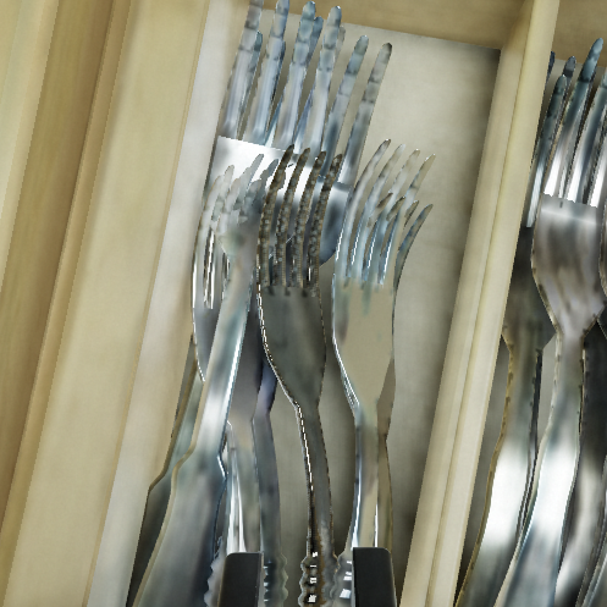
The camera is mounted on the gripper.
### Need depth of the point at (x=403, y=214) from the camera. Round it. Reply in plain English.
It's roughly 21 cm from the lens.

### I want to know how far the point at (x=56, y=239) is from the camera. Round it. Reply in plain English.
Estimated at 20 cm.

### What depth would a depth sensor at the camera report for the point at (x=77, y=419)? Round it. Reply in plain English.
17 cm from the camera.

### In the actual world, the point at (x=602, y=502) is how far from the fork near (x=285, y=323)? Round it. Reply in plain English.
About 8 cm, straight-line.

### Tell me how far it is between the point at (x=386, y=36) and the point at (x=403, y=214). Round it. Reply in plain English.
Just about 5 cm.

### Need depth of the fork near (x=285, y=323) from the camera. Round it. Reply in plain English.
20 cm.

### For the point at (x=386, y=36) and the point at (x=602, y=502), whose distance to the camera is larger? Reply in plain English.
The point at (x=386, y=36), by depth.

